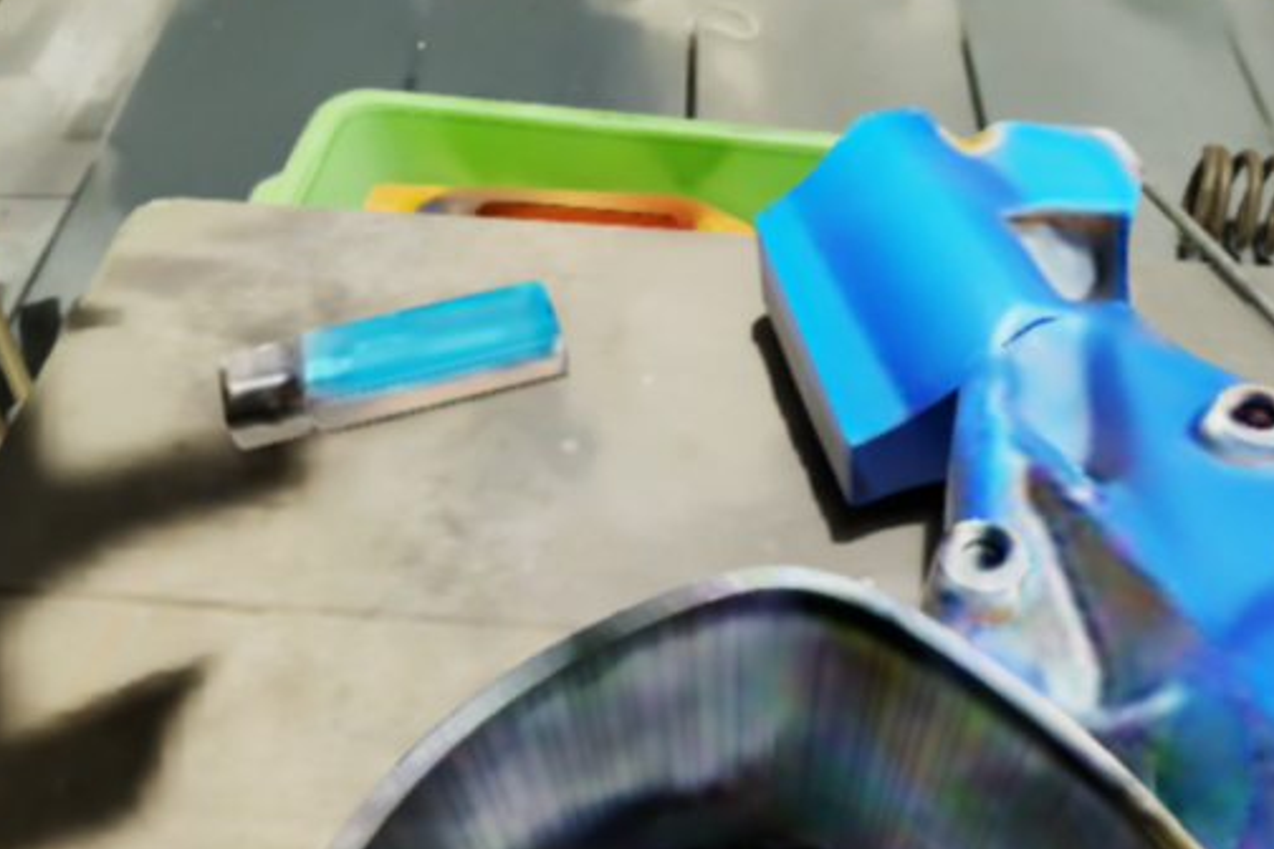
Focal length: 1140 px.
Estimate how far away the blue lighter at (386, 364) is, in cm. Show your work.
Actual span ≈ 7.6 cm
Edges: (222, 402), (558, 325)
Span in pixels = √((558 - 222)² + (402 - 325)²) = 345 px
Distance = focal length × actual span / span in pixels = 1140 × 7.6 / 345 = 25.1 cm
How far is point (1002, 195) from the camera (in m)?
0.229
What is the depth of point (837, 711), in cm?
9.6
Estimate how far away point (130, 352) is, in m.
0.277
